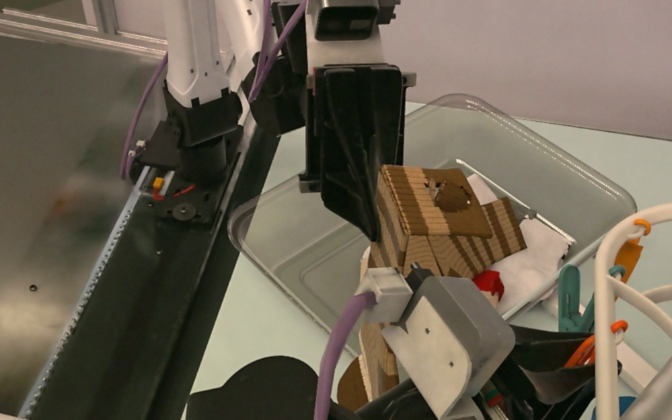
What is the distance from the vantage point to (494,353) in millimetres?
317

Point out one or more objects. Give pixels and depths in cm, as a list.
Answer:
- brown striped sock (422, 211): 45.0 cm
- white hanger (612, 283): 44.2 cm

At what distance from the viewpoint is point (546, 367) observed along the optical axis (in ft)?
1.480

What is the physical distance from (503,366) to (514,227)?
0.594m

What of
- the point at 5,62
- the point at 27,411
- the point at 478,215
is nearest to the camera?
the point at 478,215

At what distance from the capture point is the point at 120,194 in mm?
1012

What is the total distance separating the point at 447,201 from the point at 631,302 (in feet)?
0.398

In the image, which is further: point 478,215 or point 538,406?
point 478,215

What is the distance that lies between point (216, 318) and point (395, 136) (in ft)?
1.497

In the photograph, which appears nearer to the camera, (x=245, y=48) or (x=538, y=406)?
(x=538, y=406)

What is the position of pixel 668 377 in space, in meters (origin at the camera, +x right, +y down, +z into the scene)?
(0.120, 0.060, 0.273)

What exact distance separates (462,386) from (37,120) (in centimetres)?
95.9

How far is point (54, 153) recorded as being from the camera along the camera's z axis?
106.2 cm

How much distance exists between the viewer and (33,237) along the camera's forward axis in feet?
3.117

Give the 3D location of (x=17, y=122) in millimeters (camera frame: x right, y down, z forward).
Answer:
(-467, -128, 1104)

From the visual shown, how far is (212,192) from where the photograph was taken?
3.259 ft

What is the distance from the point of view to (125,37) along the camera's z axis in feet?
4.170

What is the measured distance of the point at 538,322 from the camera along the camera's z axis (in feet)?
2.932
